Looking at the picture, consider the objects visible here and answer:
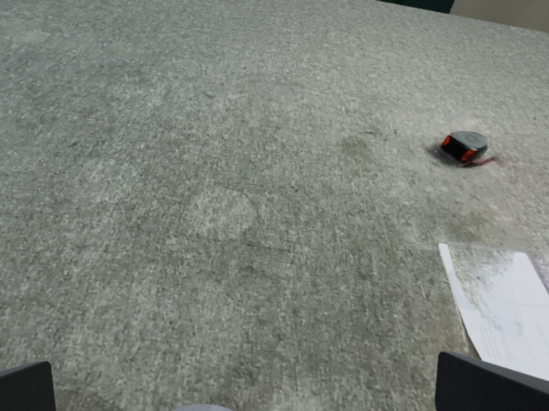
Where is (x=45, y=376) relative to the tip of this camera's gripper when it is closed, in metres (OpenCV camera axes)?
(-0.044, -0.003, -0.002)

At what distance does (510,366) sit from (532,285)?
0.448ft

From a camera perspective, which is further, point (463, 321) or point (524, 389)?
point (463, 321)

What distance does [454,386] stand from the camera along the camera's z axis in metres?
0.07

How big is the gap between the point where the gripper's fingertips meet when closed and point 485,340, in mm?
410

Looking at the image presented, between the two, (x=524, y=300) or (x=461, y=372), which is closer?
(x=461, y=372)

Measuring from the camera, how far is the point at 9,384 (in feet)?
0.22

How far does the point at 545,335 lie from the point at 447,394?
1.485 ft

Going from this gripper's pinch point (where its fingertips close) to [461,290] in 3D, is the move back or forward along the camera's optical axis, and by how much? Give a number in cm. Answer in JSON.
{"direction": "forward", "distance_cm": 35.5}

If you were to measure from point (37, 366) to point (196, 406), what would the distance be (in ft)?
0.75

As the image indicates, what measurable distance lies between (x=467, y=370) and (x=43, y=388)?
9.0cm

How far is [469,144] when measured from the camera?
0.60 meters

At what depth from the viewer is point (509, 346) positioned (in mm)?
392

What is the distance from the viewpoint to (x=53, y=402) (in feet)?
0.26

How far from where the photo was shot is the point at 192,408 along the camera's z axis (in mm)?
266

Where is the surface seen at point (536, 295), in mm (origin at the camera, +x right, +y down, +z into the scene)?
(339, 117, 443)

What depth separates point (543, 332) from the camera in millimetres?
409

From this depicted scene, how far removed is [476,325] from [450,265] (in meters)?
0.08

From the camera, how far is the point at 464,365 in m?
0.07

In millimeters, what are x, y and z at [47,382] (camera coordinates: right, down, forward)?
(-52, 40, 78)

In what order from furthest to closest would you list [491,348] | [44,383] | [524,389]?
1. [491,348]
2. [44,383]
3. [524,389]

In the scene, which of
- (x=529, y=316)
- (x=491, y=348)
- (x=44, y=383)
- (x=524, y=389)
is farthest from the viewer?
(x=529, y=316)

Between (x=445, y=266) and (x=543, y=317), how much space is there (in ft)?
0.40

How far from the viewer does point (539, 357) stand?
38.7cm

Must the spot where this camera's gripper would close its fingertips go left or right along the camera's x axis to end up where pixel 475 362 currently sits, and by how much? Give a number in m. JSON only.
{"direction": "right", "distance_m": 0.046}

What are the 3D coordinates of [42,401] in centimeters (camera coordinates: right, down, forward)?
(-5.2, 4.4, 7.6)

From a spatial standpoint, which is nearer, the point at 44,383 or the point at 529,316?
the point at 44,383
